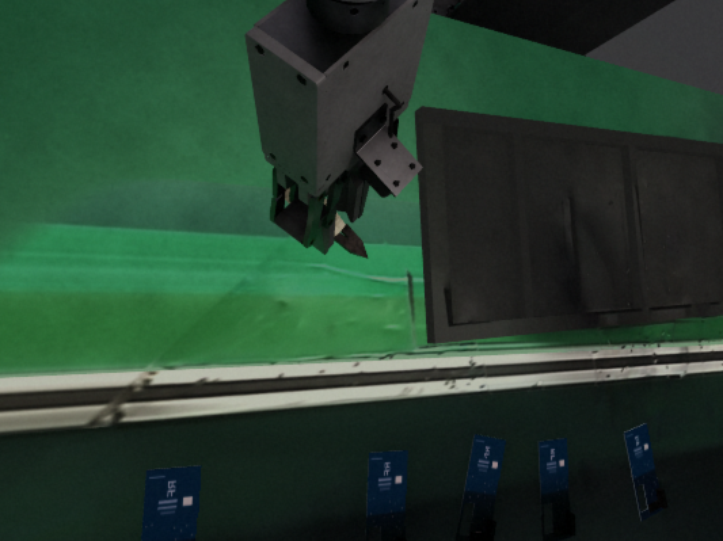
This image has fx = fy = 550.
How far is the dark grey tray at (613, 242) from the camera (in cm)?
59.6
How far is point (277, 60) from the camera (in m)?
0.231
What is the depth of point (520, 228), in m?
0.547
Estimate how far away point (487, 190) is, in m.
0.547
